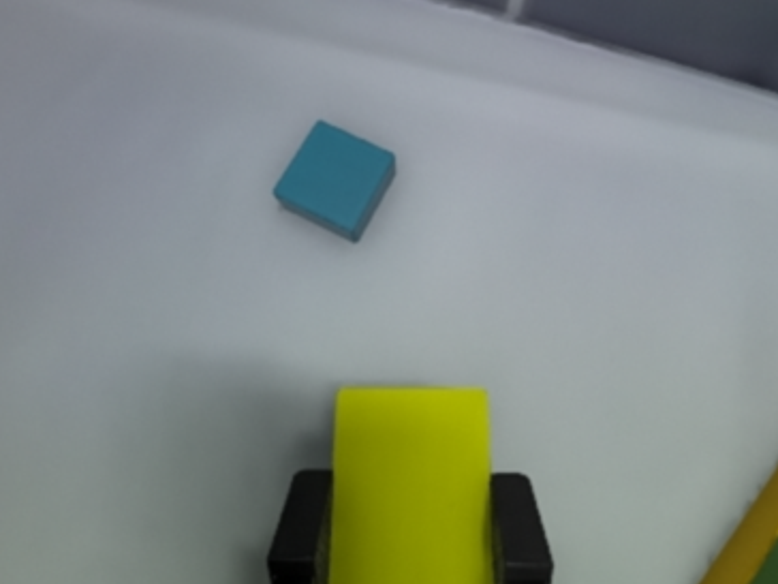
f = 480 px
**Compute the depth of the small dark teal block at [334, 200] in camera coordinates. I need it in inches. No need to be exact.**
It's 6 in away.

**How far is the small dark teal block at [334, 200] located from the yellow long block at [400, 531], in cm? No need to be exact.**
9 cm

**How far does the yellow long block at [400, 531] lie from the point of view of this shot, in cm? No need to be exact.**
Around 9 cm.

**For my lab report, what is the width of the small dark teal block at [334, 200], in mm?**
About 32 mm, judging by the image.

